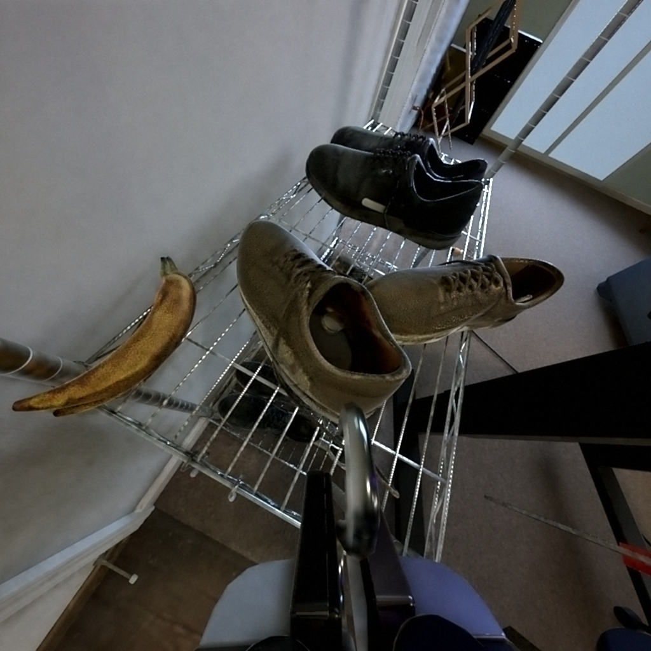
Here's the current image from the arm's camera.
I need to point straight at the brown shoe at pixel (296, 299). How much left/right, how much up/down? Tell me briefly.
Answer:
Just 3.1 centimetres to the left and 9.5 centimetres up.
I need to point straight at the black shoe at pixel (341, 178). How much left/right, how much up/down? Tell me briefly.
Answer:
Just 2.4 centimetres to the right and 33.7 centimetres up.
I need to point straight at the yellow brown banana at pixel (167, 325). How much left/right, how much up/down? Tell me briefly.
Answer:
Just 14.6 centimetres to the left and 7.0 centimetres up.
